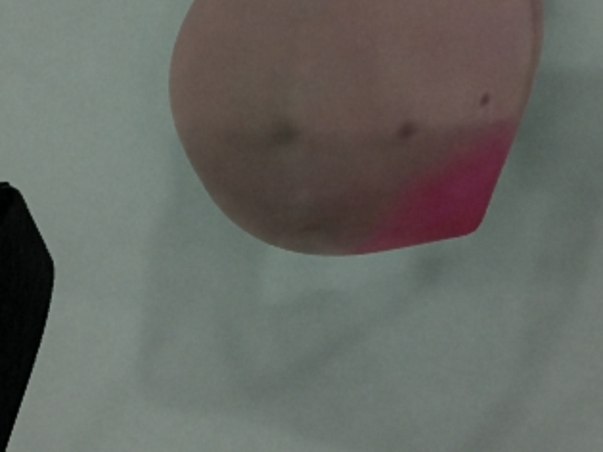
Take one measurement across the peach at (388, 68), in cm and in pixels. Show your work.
Real size ≈ 5.1 cm
Opposite edges: (192, 3), (524, 114)
Size in pixels = √((524 − 192)² + (114 − 3)²) = 350 px
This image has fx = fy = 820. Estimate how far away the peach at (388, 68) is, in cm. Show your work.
Distance = focal length × real size / size in pixels = 820 × 5.1 / 350 = 11.9 cm
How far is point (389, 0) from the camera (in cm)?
10.7
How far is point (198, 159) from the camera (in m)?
0.126
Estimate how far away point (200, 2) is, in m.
0.118
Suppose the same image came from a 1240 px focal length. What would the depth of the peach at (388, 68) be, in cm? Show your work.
Distance = focal length × real size / size in pixels = 1240 × 5.1 / 350 = 18.1 cm
